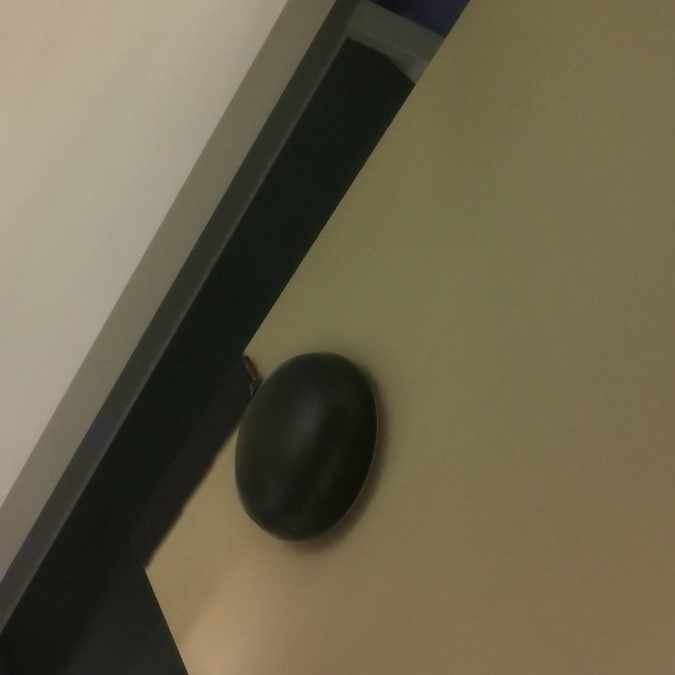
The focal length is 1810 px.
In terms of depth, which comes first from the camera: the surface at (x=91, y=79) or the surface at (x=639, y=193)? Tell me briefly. Going with the surface at (x=639, y=193).
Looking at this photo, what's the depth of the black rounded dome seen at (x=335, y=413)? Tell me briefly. Maybe 0.777 m.
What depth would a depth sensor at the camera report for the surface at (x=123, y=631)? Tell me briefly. About 2.248 m.
